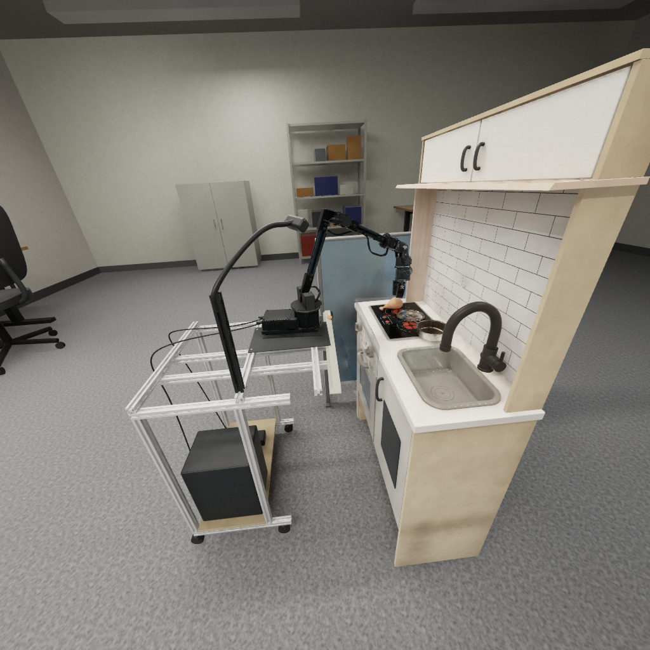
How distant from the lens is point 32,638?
752 mm

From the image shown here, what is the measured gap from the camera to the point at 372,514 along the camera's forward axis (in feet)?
3.238

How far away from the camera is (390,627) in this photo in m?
0.735

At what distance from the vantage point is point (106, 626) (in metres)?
0.766

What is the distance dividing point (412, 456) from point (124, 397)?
176.3 centimetres

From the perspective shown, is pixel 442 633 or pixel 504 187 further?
pixel 442 633

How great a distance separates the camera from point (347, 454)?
1.212 meters

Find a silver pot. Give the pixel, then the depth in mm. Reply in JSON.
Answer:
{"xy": [428, 327], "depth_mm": 890}

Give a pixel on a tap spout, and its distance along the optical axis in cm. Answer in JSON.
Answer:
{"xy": [496, 320], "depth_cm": 61.9}

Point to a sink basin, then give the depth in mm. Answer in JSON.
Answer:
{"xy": [434, 382], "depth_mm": 754}

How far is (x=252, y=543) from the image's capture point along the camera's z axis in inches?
36.51

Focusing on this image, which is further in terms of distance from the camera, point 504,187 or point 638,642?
point 638,642

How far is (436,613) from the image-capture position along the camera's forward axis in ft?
2.472

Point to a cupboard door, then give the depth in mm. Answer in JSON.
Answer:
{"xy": [540, 150], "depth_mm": 445}

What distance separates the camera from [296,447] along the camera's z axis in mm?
1259

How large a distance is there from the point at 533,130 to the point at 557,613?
120.2 cm

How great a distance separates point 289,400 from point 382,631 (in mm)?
697

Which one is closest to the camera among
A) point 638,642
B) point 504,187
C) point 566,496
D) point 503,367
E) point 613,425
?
point 504,187

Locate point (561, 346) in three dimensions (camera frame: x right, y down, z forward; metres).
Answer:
(0.436, 0.040, 0.493)

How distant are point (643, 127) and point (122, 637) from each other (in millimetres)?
1536

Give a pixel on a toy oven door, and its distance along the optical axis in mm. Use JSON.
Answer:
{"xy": [369, 379], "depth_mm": 967}

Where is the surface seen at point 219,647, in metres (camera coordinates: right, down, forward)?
(-0.283, 0.867, 0.719)
